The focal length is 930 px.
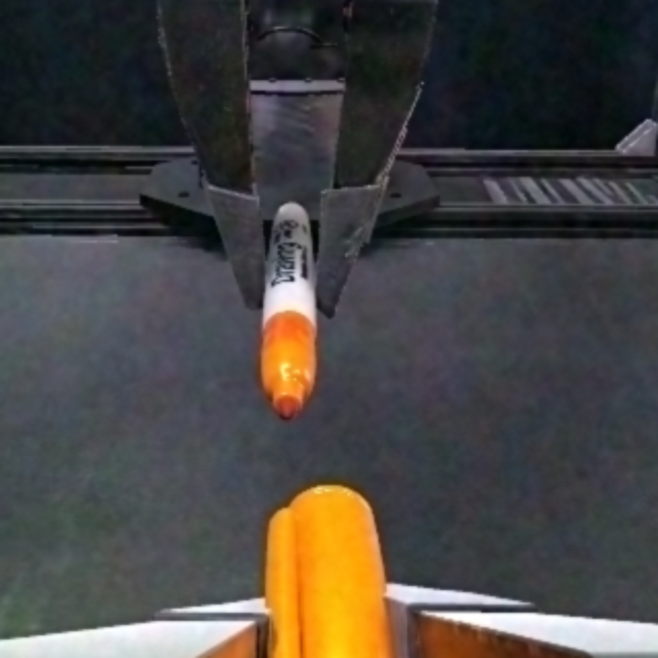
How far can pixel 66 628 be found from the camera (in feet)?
0.92

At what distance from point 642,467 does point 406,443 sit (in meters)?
0.09

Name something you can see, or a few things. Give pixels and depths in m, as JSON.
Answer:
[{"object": "marker pen", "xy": [286, 373], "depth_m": 0.179}]

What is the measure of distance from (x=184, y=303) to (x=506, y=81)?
17.20 inches

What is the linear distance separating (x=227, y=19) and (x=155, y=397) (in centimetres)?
23.6

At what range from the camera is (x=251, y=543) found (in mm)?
321

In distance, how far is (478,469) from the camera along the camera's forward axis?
368mm

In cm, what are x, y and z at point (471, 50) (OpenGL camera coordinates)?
(12.5, 24.5, -80.5)

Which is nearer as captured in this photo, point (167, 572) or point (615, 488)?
point (167, 572)

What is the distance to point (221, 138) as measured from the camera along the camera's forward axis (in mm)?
213

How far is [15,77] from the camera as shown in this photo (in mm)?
790

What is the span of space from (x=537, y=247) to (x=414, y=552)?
341 millimetres

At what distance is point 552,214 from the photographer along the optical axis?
63.3 centimetres

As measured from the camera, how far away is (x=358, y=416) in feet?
1.32

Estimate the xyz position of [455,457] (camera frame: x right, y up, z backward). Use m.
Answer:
(0.049, -0.050, -0.376)

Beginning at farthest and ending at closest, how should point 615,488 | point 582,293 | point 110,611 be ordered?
1. point 582,293
2. point 615,488
3. point 110,611

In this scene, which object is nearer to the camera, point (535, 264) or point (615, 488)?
point (615, 488)

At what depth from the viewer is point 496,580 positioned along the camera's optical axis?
309mm
